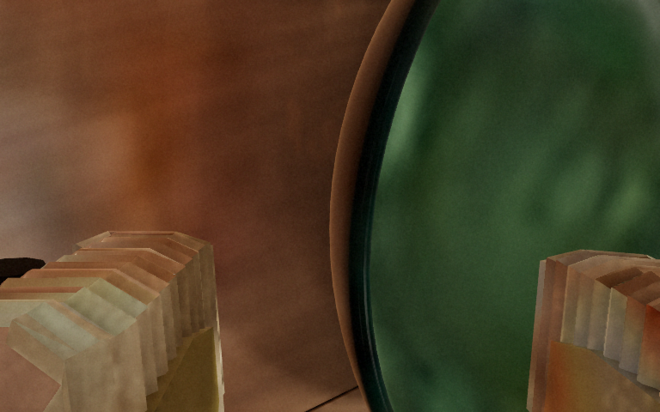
* **the surface at x=612, y=126 depth from viewpoint:** 24.5 cm
* **the surface at x=81, y=41 distance from fingertips:** 9.1 cm
* **the surface at x=612, y=126 left or right of hand:** right
